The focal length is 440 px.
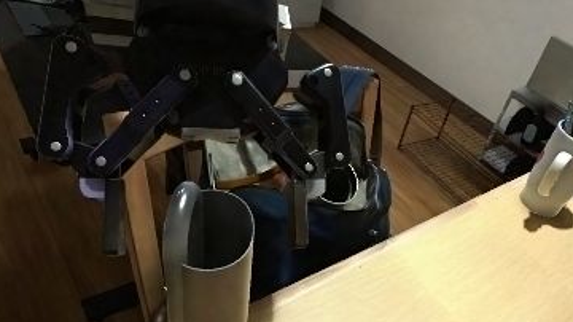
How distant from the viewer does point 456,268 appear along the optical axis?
0.592 metres

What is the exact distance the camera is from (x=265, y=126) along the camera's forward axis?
23.7 centimetres

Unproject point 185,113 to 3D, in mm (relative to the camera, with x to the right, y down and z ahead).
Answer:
(-50, -23, 238)

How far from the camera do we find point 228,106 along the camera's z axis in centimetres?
24.2

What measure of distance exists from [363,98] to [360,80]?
0.066 m

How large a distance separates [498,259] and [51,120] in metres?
0.602

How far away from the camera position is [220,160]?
2.176 feet

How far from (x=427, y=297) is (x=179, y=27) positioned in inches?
18.01

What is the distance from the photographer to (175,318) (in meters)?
0.211

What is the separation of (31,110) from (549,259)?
2.713ft

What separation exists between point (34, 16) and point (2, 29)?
7.4 cm

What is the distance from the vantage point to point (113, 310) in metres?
1.255

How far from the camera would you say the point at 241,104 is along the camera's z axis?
239mm

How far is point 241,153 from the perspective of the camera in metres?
0.675

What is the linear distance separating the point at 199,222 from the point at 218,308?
43 mm

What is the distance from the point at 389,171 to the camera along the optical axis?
207.2 cm

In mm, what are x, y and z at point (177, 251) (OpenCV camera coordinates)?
(-43, 37, 185)

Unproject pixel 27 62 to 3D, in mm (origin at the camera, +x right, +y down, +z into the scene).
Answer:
(-434, -161, 852)
